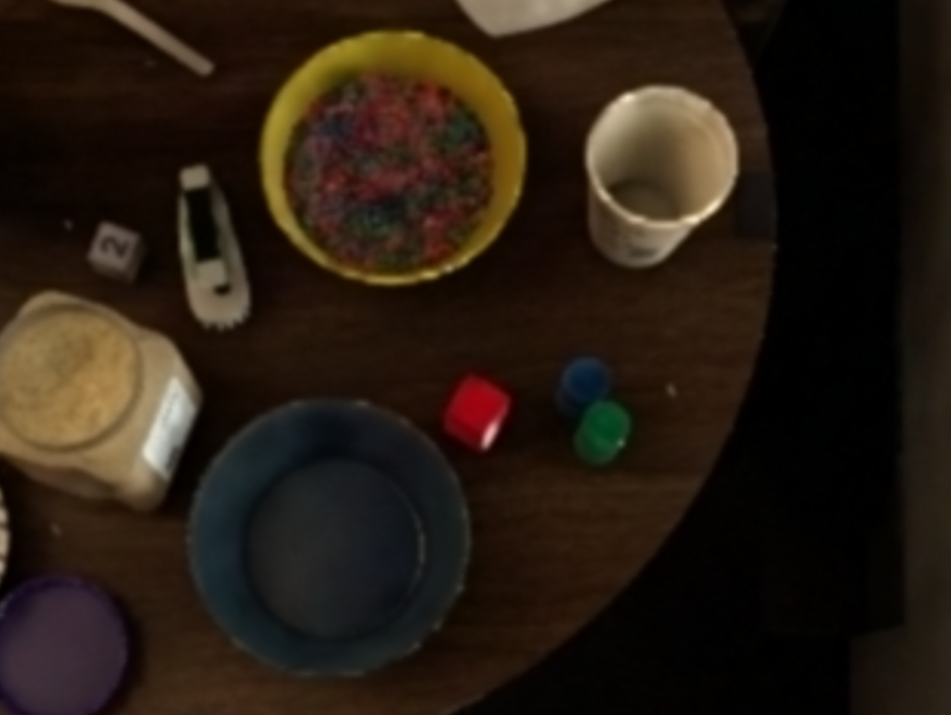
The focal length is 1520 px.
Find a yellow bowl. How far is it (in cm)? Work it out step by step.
Pixel: (461, 72)
Edges: (261, 158), (524, 158)
Span in pixels = 524 - 261 = 263 px
Actual span ~ 17.4 cm
Depth = focal length * actual span / span in pixels = 1520 * 17.4 / 263 = 100.6 cm
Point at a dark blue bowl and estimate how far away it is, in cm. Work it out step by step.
Pixel: (360, 529)
Edges: (187, 538), (469, 538)
Span in pixels = 469 - 187 = 282 px
Actual span ~ 17.5 cm
Depth = focal length * actual span / span in pixels = 1520 * 17.5 / 282 = 94.3 cm
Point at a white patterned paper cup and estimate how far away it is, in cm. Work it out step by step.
Pixel: (664, 145)
Edges: (598, 119), (699, 220)
Span in pixels = sqrt((699 - 598)**2 + (220 - 119)**2) = 143 px
Actual span ~ 9.1 cm
Depth = focal length * actual span / span in pixels = 1520 * 9.1 / 143 = 96.7 cm
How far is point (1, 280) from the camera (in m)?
1.05
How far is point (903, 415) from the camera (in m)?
1.97
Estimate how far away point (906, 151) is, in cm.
202.2
